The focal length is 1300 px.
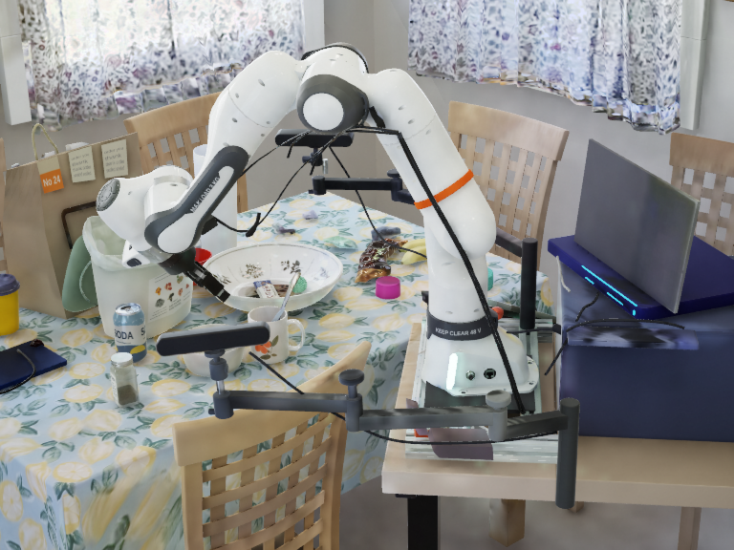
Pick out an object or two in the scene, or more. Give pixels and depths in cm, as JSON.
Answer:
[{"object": "laptop", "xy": [632, 224], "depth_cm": 233.1}, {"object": "wooden chair", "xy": [204, 445], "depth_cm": 217.7}, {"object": "glass spice jar", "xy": [125, 387], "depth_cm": 256.8}]

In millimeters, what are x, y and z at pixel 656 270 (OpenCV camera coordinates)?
(505, -8, 2278)

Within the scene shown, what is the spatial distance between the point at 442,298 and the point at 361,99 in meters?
0.42

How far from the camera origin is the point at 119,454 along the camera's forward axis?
7.968 ft

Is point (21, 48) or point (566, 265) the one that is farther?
point (21, 48)

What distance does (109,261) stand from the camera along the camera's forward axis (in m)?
2.75

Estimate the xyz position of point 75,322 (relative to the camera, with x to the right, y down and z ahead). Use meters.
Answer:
(-0.658, 0.107, 2.942)

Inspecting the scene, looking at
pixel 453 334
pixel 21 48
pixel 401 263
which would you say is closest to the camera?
pixel 453 334

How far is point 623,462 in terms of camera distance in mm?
2282

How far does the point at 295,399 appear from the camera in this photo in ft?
6.58

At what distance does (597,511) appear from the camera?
3543 mm

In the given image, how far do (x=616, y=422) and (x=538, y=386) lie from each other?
17.8 centimetres

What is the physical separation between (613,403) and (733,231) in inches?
50.15

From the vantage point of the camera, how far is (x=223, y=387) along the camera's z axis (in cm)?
202.7

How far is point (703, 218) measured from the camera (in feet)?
11.43

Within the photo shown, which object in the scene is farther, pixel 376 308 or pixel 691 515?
pixel 691 515

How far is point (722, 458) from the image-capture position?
2288 mm

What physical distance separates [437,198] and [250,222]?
129.9cm
